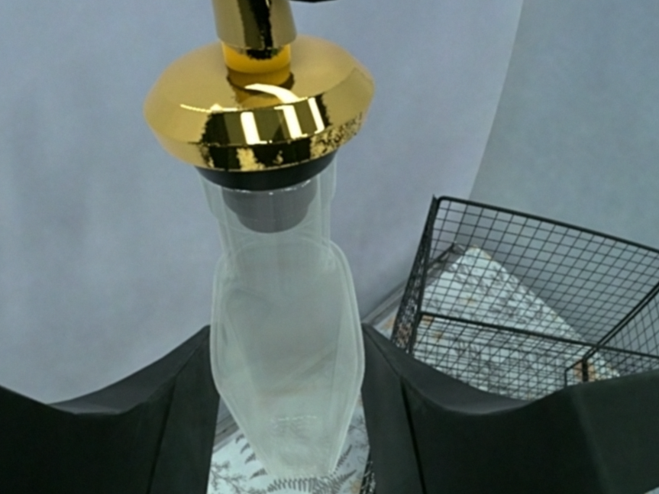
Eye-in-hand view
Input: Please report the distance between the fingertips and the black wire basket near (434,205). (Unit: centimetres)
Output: 19.9 cm
